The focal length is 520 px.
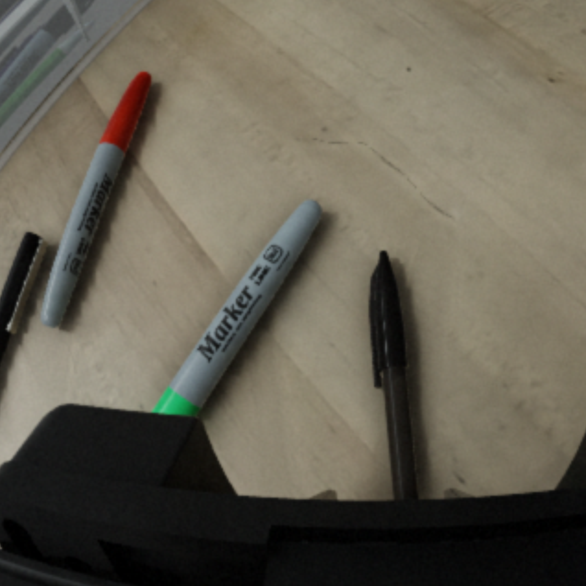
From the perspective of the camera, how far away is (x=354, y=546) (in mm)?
38

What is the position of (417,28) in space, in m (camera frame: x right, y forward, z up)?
(0.061, 0.235, 0.133)

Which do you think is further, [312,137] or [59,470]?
[312,137]

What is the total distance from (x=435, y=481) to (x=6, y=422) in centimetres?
17.4

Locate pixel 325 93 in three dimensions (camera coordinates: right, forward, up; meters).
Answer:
(0.014, 0.229, 0.092)

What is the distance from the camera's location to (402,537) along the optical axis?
38 millimetres

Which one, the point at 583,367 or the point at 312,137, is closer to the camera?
the point at 583,367

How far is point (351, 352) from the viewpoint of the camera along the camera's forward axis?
0.18 metres

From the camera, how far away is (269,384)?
18.5 centimetres

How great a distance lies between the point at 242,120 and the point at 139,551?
0.21 m

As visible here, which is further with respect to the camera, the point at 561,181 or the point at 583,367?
the point at 561,181

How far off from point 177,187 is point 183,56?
87 millimetres

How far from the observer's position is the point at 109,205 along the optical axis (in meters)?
0.23

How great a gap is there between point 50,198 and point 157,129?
64 millimetres

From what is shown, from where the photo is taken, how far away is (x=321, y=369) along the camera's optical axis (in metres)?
0.18

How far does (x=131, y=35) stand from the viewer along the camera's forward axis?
0.28 meters

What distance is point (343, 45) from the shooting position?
239mm
